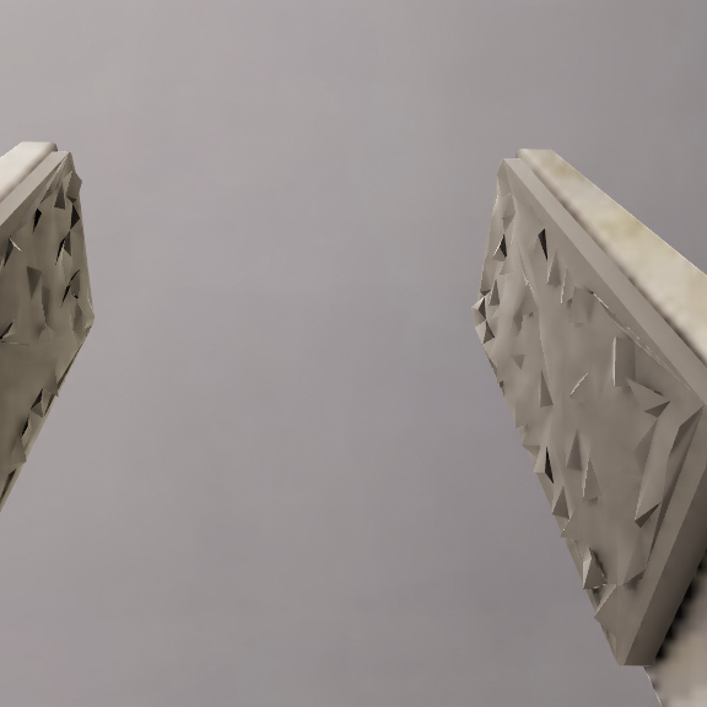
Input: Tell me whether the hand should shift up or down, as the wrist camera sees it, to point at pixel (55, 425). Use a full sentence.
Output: To face pixel (55, 425) head-on, the arm should shift in its camera frame down.
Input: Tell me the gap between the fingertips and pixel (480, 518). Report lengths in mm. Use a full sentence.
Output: Pixel (480, 518) sits 201 millimetres from the gripper's fingertips.
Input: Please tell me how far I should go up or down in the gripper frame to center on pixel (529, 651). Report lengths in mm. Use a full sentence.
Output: On the wrist cam picture, pixel (529, 651) is away from where the fingers aim, vertically, by 191 millimetres down.
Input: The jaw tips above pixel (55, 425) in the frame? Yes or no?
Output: Yes.
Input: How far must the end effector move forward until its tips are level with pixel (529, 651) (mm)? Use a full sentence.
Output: Along the tool axis, pixel (529, 651) sits beyond the tool tip by 91 millimetres.
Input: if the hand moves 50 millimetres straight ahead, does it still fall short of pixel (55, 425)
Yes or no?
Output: Yes.
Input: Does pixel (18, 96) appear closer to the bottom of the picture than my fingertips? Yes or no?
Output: No.
